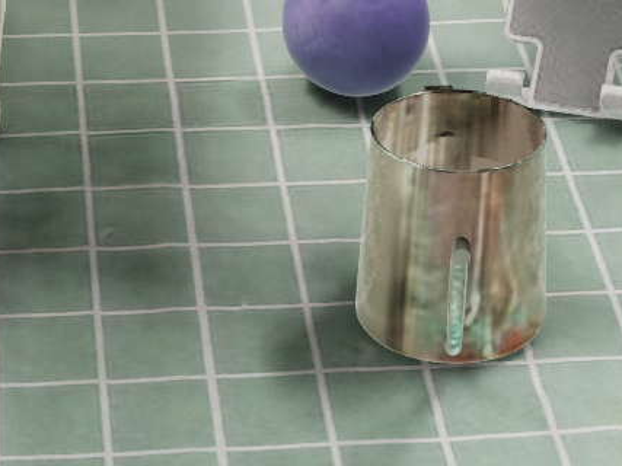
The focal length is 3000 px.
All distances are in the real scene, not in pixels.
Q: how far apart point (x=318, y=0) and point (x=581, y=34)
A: Approx. 11.5 cm
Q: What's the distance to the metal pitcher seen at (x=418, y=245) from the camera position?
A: Approx. 107.4 cm
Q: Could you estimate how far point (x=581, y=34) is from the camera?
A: Approx. 127.1 cm
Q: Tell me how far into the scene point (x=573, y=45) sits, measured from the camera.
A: Approx. 127.1 cm
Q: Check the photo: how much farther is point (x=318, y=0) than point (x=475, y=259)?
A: Approx. 17.4 cm
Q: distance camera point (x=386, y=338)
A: Approx. 109.8 cm
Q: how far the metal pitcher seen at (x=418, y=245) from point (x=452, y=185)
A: Approx. 2.8 cm
